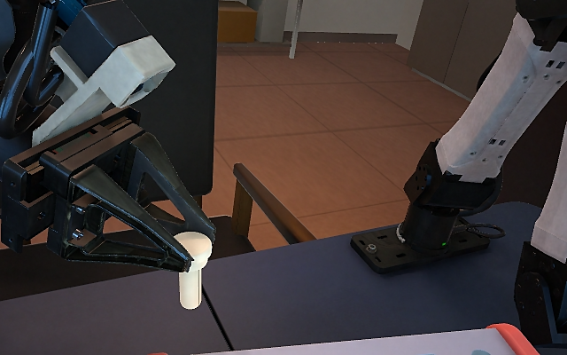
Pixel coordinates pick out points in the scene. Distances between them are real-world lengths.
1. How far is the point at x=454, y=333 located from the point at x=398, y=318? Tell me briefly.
Looks like 23.2 centimeters.
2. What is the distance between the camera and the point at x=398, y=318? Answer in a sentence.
I'd say 56.2 centimeters.
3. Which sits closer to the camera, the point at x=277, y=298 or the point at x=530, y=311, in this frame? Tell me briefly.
Should be the point at x=530, y=311.
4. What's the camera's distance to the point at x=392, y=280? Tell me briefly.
Around 61.6 centimeters.
